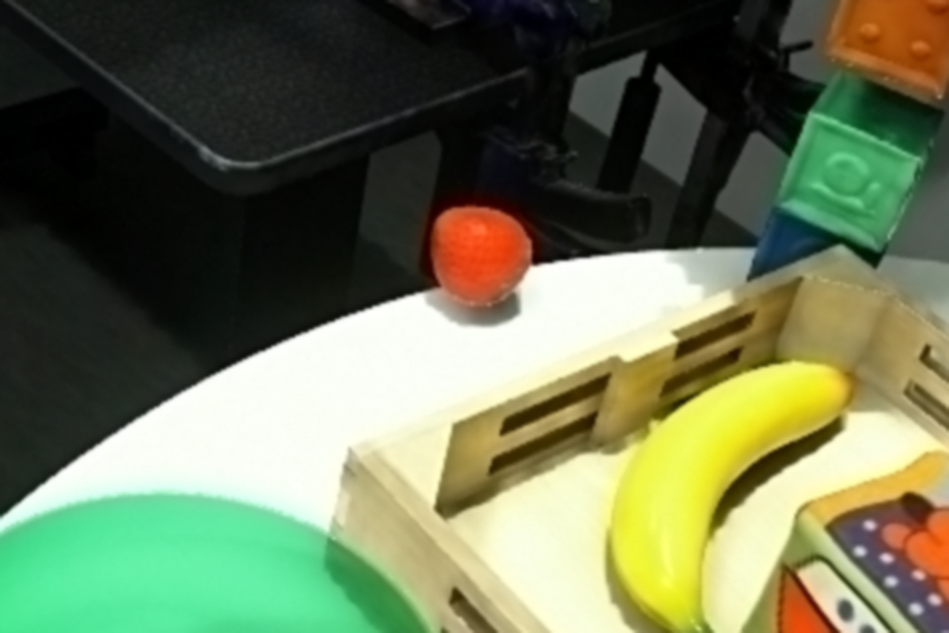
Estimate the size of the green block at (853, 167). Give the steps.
True span ~ 7.4 cm
Endpoints: (826, 231), (887, 88)
Span in pixels = sqrt((887 - 826)**2 + (231 - 88)**2) = 155 px
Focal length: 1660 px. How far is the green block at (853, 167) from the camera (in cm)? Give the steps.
Depth = focal length * true span / span in pixels = 1660 * 7.4 / 155 = 79.3 cm
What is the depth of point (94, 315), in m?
1.797
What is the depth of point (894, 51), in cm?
69.4
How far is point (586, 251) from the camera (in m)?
0.885
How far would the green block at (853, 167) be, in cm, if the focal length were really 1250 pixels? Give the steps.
Depth = focal length * true span / span in pixels = 1250 * 7.4 / 155 = 59.7 cm
